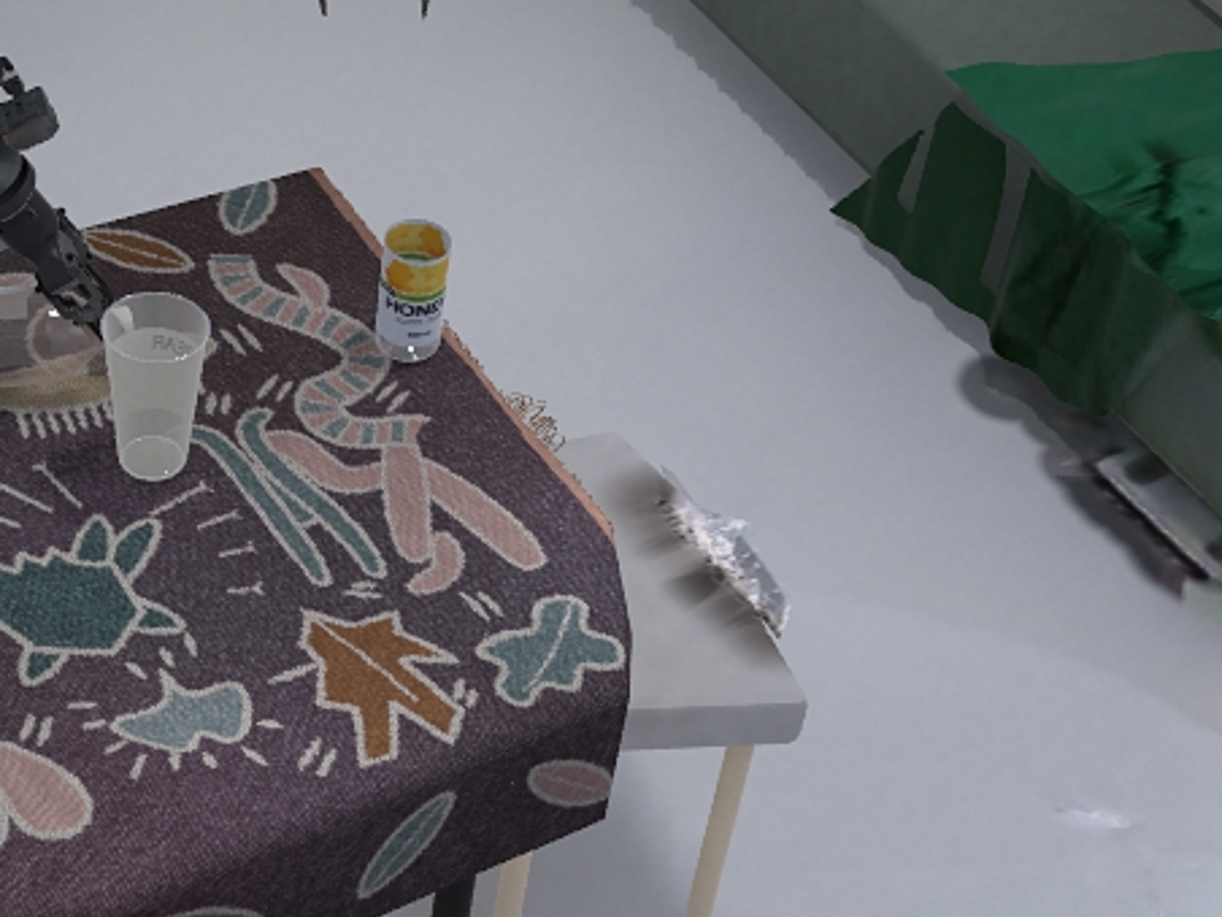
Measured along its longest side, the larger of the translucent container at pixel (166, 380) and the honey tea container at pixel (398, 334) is the translucent container.
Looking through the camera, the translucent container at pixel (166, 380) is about 2.17 m away.
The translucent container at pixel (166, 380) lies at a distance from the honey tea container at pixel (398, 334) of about 0.28 m.
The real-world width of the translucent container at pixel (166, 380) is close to 0.07 m.
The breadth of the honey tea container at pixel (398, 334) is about 0.06 m.
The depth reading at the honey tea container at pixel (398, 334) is 2.40 m.
